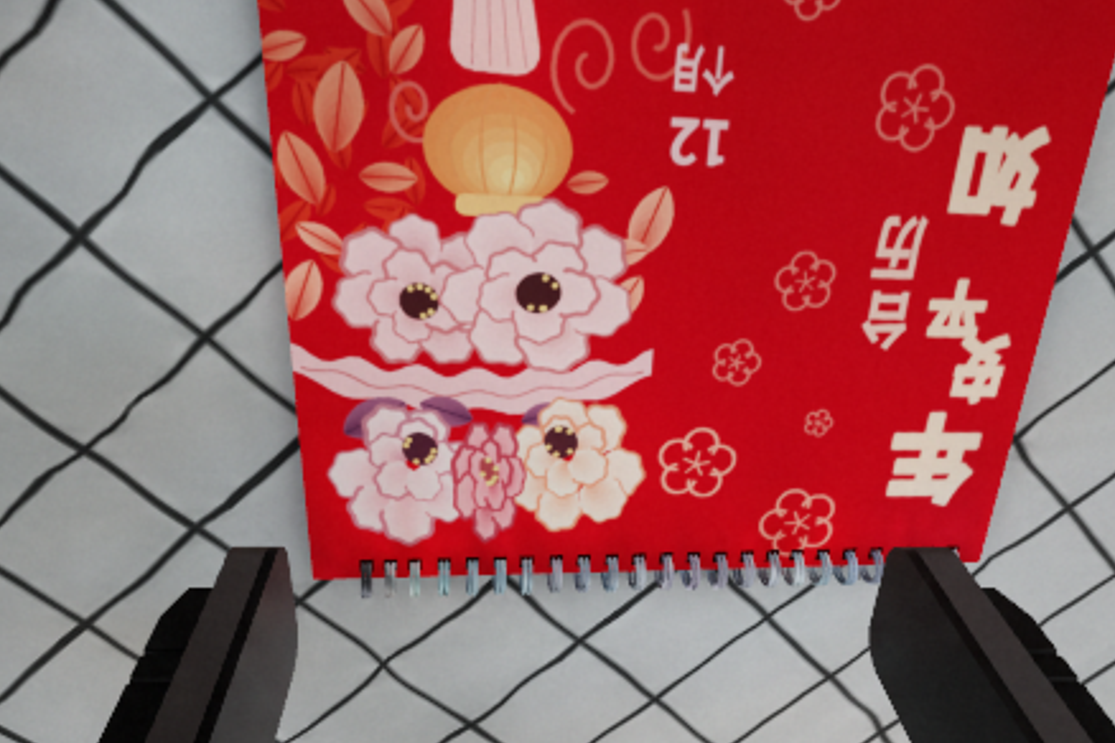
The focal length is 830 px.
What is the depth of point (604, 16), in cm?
18.7
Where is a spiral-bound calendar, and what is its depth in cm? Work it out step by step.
Position in the image: (518, 352)
Opposite edges: (278, 205), (1050, 292)
Apparent size = sqrt((1050 - 278)**2 + (292 - 205)**2) = 777 px
Actual size ~ 20.4 cm
Distance from the camera = focal length * actual size / apparent size = 830 * 20.4 / 777 = 21.8 cm
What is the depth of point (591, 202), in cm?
20.3
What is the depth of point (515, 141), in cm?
19.5
